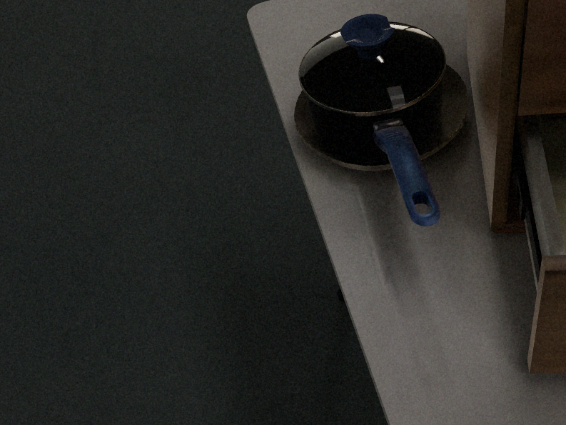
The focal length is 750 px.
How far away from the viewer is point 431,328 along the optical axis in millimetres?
744

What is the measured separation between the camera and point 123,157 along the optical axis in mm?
2174

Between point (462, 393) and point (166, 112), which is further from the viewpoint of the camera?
point (166, 112)

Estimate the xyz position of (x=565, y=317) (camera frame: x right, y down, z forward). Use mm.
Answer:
(229, 85, 606)

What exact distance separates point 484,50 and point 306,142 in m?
0.239

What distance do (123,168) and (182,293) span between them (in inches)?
20.24

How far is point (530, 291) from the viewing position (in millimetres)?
751

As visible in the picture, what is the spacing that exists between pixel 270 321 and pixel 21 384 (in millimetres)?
578

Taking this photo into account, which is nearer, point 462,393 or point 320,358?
point 462,393

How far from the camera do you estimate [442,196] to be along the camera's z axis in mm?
856

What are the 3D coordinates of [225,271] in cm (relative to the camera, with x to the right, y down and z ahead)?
(-13.9, 14.3, 182.1)

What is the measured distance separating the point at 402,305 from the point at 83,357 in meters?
1.146

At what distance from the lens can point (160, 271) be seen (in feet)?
6.096

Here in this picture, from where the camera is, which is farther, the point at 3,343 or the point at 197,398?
the point at 3,343

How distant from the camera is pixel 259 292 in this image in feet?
5.773

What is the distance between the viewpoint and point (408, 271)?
79.5 centimetres

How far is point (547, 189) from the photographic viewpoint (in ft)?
2.177
